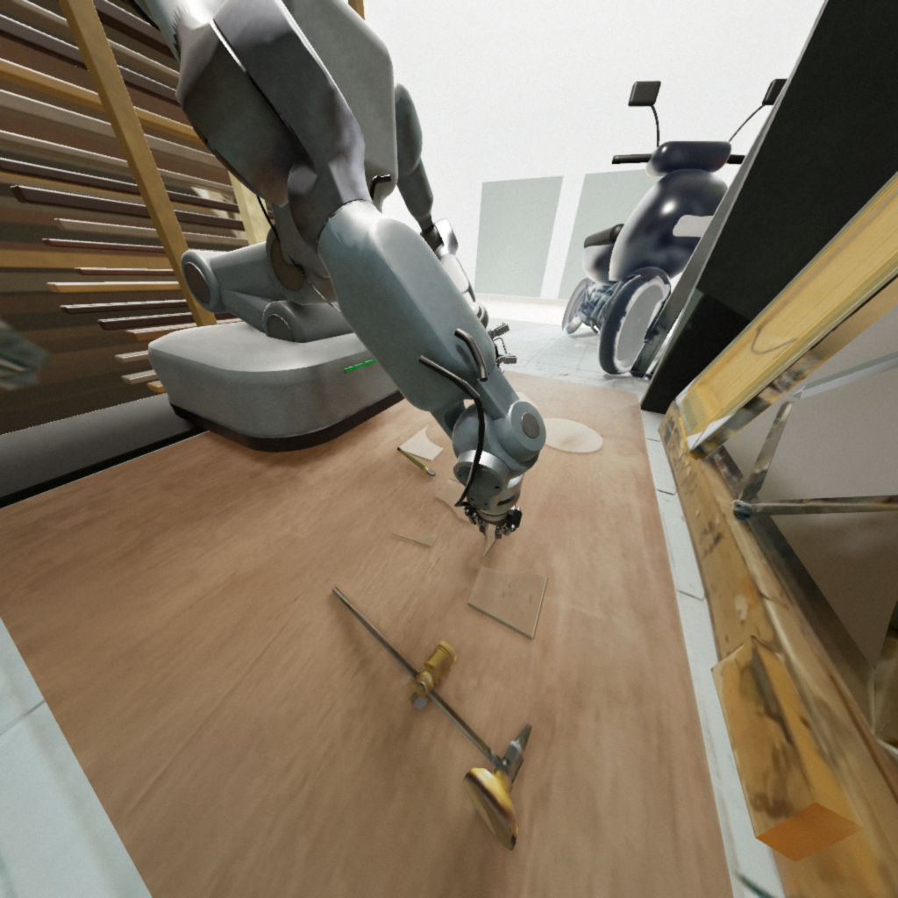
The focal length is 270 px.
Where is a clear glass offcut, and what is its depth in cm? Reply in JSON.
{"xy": [500, 604], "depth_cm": 43.1}
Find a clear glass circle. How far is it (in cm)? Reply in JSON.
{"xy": [589, 440], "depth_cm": 87.7}
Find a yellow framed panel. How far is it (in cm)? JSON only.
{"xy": [801, 329], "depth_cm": 55.4}
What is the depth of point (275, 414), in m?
0.617
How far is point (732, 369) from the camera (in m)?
0.718
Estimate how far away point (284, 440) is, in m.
0.649
